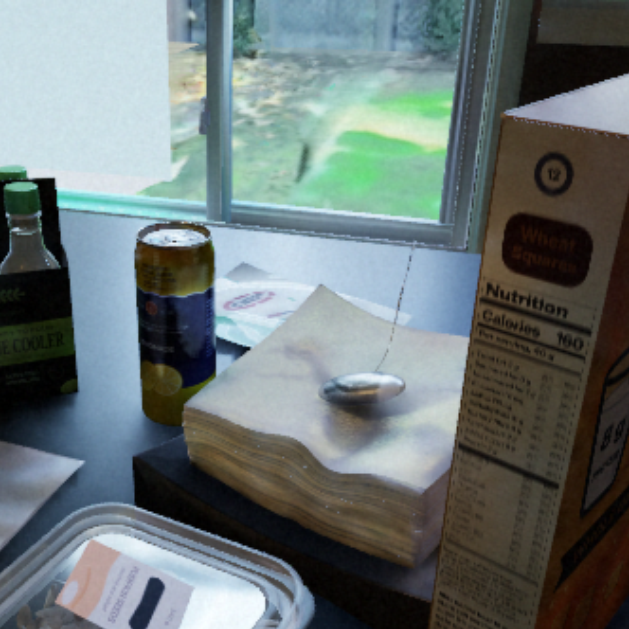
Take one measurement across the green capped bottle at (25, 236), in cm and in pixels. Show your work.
True span ≈ 4.2 cm
Edges: (23, 214), (29, 270)
Span in pixels = √((29 - 23)² + (270 - 214)²) = 56 px
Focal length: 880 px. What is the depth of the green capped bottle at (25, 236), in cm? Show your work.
Distance from the camera = focal length · true span / span in pixels = 880 · 4.2 / 56 = 66.0 cm
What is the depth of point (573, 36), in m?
1.348
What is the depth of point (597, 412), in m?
0.332
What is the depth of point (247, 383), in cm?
54.5
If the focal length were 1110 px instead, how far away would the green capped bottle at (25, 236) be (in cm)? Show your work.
Distance from the camera = focal length · true span / span in pixels = 1110 · 4.2 / 56 = 83.2 cm
